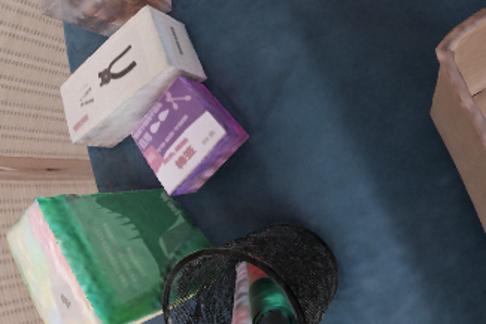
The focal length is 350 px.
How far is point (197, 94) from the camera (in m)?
0.26
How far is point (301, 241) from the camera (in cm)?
21.2
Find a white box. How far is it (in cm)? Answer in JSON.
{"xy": [99, 120], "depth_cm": 27.6}
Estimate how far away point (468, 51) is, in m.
0.09
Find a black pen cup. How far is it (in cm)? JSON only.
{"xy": [307, 253], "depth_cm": 19.8}
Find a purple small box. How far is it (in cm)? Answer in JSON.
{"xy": [169, 142], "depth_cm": 26.0}
